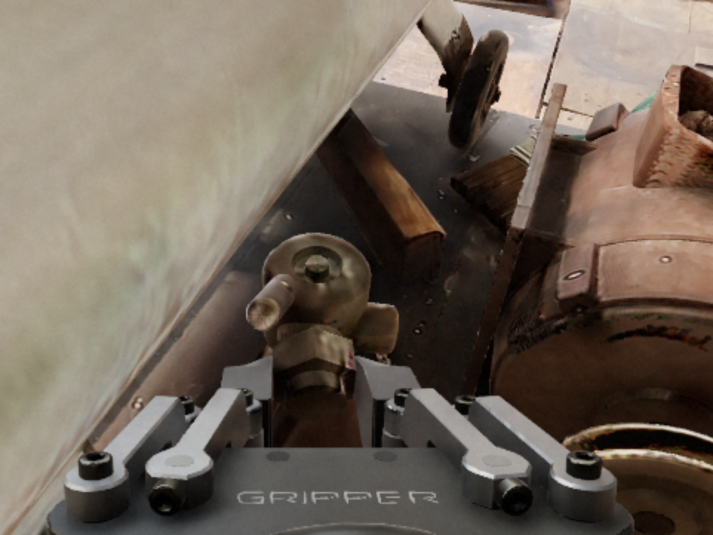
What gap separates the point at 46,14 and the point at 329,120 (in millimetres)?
215

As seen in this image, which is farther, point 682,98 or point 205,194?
point 682,98

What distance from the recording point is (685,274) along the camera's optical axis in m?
0.364

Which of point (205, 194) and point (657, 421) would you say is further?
point (657, 421)

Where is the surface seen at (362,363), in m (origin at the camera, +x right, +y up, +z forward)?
(0.001, -0.027, 0.211)

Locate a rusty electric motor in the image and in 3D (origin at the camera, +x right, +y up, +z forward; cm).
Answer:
(678, 286), at (14.3, -0.9, 36.0)

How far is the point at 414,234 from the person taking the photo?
56.9 centimetres

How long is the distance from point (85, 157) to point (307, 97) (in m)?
0.155

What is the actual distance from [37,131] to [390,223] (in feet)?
1.282

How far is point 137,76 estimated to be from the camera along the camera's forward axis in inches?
9.77

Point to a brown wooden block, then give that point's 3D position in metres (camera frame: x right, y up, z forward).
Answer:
[399,230], at (0.030, 0.027, 0.575)

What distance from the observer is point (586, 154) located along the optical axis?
471 mm

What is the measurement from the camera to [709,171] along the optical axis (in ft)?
1.307

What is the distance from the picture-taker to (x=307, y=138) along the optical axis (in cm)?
39.0

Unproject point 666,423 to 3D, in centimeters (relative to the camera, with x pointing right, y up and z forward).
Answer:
(15.3, -7.8, 39.7)

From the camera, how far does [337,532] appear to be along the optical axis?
0.300 feet

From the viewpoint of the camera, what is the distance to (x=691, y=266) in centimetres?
36.7

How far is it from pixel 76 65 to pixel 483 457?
171 mm
